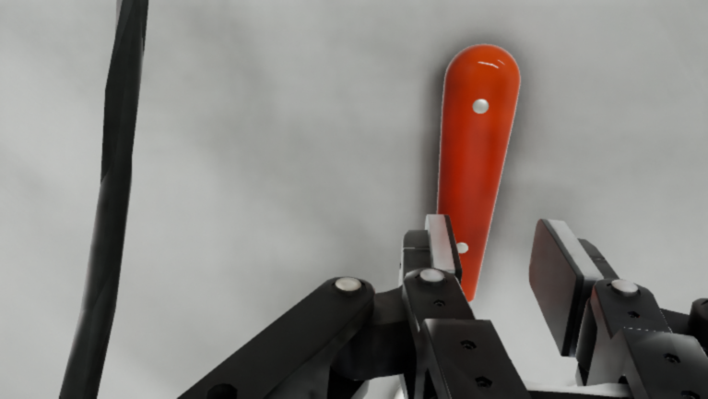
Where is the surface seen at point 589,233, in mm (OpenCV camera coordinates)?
(82, 12, 197)

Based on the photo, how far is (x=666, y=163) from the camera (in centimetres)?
18.1

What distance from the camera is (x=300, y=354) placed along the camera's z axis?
0.326 ft

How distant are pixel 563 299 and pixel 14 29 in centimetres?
17.4

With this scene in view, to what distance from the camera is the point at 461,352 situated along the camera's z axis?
92 mm

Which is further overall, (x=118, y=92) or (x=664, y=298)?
(x=664, y=298)

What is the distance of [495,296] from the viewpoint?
215 millimetres

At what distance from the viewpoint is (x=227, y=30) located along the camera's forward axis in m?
0.17

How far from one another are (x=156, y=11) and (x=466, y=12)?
89mm

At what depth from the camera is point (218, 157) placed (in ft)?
0.62

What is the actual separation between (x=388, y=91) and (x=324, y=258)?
2.70 inches

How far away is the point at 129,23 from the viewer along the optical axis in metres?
0.09

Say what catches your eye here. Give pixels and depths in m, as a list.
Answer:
- red handled utensil (473, 89): 0.161 m

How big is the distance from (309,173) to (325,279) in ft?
0.15

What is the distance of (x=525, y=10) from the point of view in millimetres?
159

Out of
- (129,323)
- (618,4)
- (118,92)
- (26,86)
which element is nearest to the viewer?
(118,92)

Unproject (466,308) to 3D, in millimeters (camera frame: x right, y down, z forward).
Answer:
(23, 22, 114)

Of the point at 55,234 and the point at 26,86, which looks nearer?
the point at 26,86
